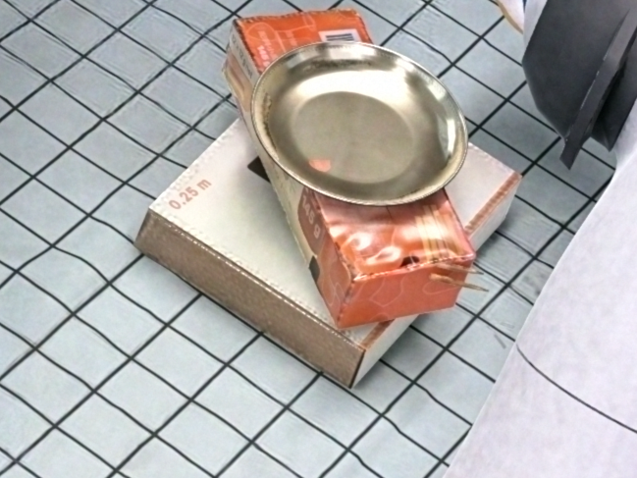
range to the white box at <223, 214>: 1.64 m
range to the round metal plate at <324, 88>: 1.65 m
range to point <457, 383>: 1.65 m
